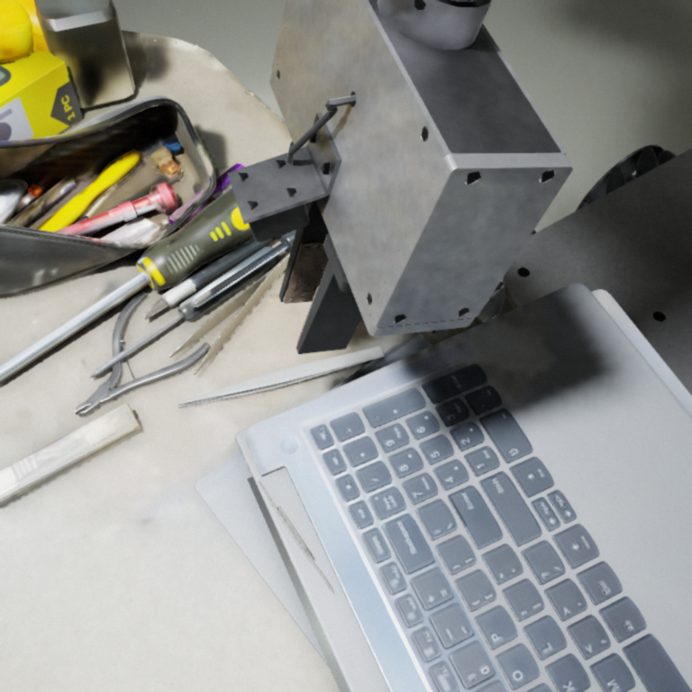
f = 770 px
Looking at this photo, what's the depth of the small tools at column 62, row 186?
[A] 96.3 centimetres [B] 184.0 centimetres [C] 50.4 centimetres
[C]
Checking: how far is point column 520, row 509 from my camera right now?
[A] 18.5 centimetres [B] 38.8 centimetres [C] 4.2 centimetres [D] 8.8 centimetres
[B]
The silver tweezers at column 285, row 375 is how far from the camera?
[A] 20.1 centimetres [B] 43.9 centimetres
[B]
How far does the camera sit from the grey nippers at column 95, row 399?
[A] 67.0 centimetres [B] 17.5 centimetres [C] 42.8 centimetres [D] 27.3 centimetres
[C]
What's the camera depth reading for the narrow blade case at column 31, row 474?
[A] 65.6 centimetres [B] 39.9 centimetres [C] 24.2 centimetres
[B]
Checking: how far is point column 441, row 186 from my camera right now?
[A] 39.8 centimetres [B] 22.6 centimetres
[B]
Out of point column 60, row 511 and point column 81, row 98, which one is the farther away?
[A] point column 60, row 511 [B] point column 81, row 98
[B]
does the camera sit more than 16 centimetres from point column 120, row 675
[A] Yes [B] No
[A]
